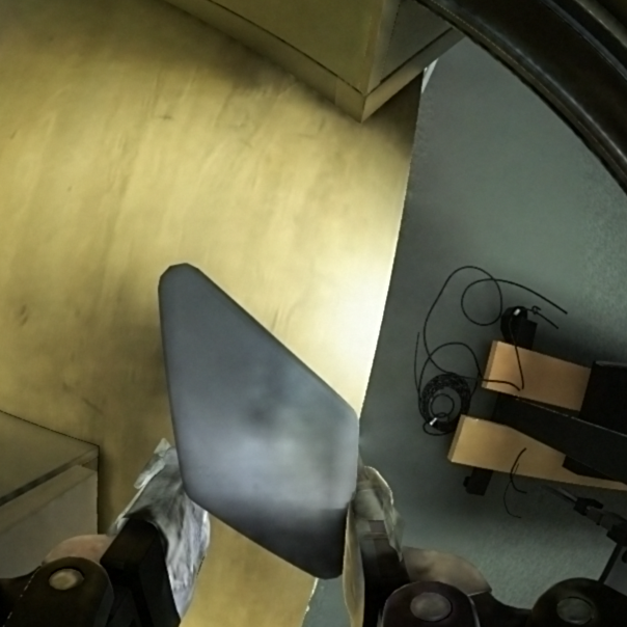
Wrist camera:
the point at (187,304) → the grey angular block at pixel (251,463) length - 3.2 cm
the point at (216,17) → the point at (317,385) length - 34.0 cm
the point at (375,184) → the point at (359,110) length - 5.6 cm
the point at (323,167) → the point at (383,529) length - 26.0 cm
